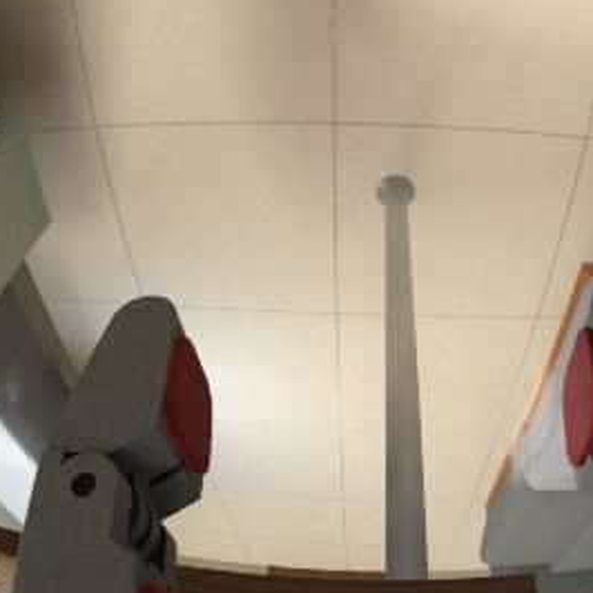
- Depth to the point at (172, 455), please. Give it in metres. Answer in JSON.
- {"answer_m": 0.121}
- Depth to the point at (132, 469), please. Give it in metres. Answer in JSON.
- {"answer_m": 0.116}
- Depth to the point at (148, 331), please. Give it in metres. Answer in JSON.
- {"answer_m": 0.136}
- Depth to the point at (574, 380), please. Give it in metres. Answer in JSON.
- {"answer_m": 0.126}
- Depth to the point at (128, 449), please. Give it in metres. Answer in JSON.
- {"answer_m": 0.112}
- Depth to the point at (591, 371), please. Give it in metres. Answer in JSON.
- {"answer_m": 0.109}
